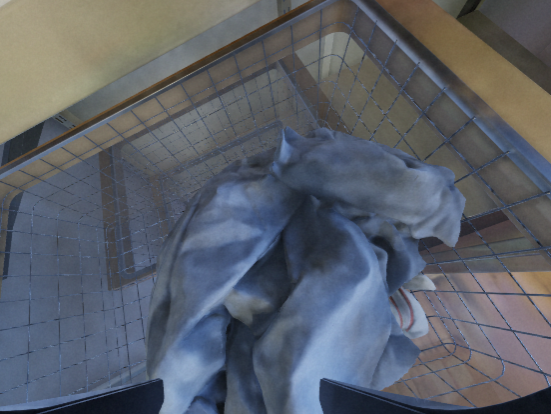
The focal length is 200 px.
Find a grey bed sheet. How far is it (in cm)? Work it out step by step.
Pixel: (233, 313)
Edges: (161, 245), (407, 372)
Size in the image = √((407 - 161)² + (372 - 245)²) = 277 px
Physical size ≈ 24.3 cm
Depth = focal length · physical size / size in the image = 200 · 24.3 / 277 = 17.5 cm
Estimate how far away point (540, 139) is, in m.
0.131
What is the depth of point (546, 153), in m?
0.128
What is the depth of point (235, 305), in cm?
17.0
